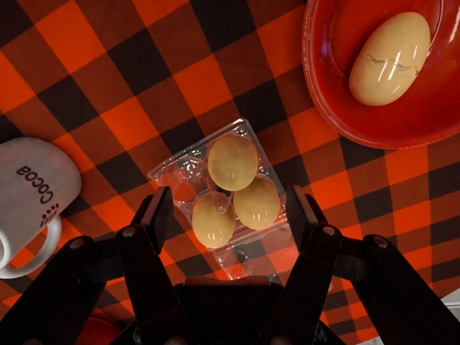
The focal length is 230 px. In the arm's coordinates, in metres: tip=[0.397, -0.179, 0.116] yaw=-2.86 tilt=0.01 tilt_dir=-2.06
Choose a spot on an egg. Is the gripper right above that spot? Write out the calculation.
Egg: pixel (236, 153)
Going straight down, the gripper lands at: (228, 174)
Error right in the image ≈ 0.006 m
Error up in the image ≈ 0.013 m
Image right, in the arm's axes = (cos(yaw), sin(yaw)) = (cos(-2.86), sin(-2.86)) = (-0.961, -0.278)
Image up, in the arm's axes = (-sin(yaw), cos(yaw)) = (0.278, -0.961)
Move = error right · image right + error up · image up = 0.006 · (-0.961, -0.278) + 0.013 · (0.278, -0.961) = (-0.002, -0.014) m
New position = tip + move = (0.397, -0.179) + (-0.002, -0.014) = (0.395, -0.193) m
Length of the move = √((-0.002)² + (-0.014)²) = 0.014 m
Lined up (within 0.02 m)? 0.014 < 0.02, so yes
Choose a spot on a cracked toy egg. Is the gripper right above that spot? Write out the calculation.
Cracked toy egg: pixel (405, 31)
Going straight down, the gripper lands at: (228, 174)
Error right in the image ≈ 0.119 m
Error up in the image ≈ 0.095 m
Image right, in the arm's axes = (cos(yaw), sin(yaw)) = (cos(-2.86), sin(-2.86)) = (-0.961, -0.278)
Image up, in the arm's axes = (-sin(yaw), cos(yaw)) = (0.278, -0.961)
Move = error right · image right + error up · image up = 0.119 · (-0.961, -0.278) + 0.095 · (0.278, -0.961) = (-0.088, -0.124) m
New position = tip + move = (0.397, -0.179) + (-0.088, -0.124) = (0.309, -0.303) m
Length of the move = √((-0.088)² + (-0.124)²) = 0.152 m
Lined up (within 0.02 m)? 0.152 ≥ 0.02, so no
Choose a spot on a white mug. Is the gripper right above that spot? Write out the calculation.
White mug: pixel (52, 185)
Going straight down, the gripper lands at: (228, 174)
Error right in the image ≈ -0.162 m
Error up in the image ≈ -0.026 m
Image right, in the arm's axes = (cos(yaw), sin(yaw)) = (cos(-2.86), sin(-2.86)) = (-0.961, -0.278)
Image up, in the arm's axes = (-sin(yaw), cos(yaw)) = (0.278, -0.961)
Move = error right · image right + error up · image up = -0.162 · (-0.961, -0.278) + (-0.026) · (0.278, -0.961) = (0.148, 0.070) m
New position = tip + move = (0.397, -0.179) + (0.148, 0.070) = (0.545, -0.109) m
Length of the move = √(0.148² + 0.070²) = 0.164 m
Lined up (within 0.02 m)? 0.164 ≥ 0.02, so no
